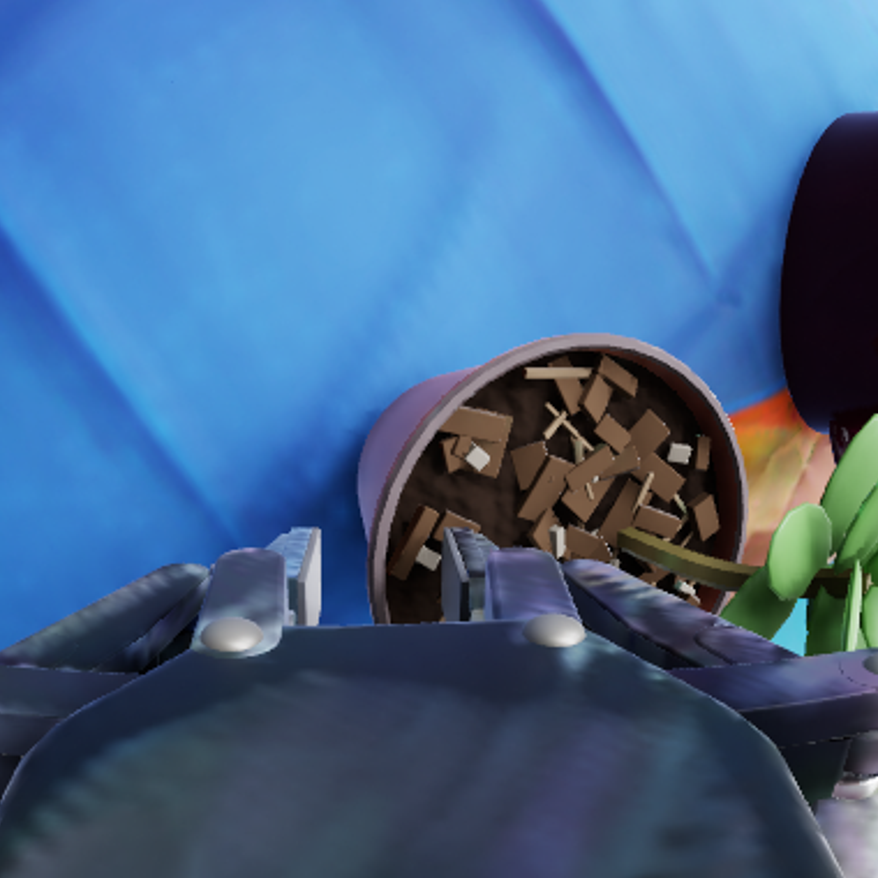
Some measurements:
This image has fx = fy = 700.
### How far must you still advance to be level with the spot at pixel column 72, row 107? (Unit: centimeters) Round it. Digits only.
7

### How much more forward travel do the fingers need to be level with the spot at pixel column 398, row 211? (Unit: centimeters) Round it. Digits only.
10

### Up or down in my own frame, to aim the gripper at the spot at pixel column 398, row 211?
up

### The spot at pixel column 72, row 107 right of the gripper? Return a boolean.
false

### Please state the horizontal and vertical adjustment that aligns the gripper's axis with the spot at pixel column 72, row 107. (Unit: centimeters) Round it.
11 to the left and 14 up

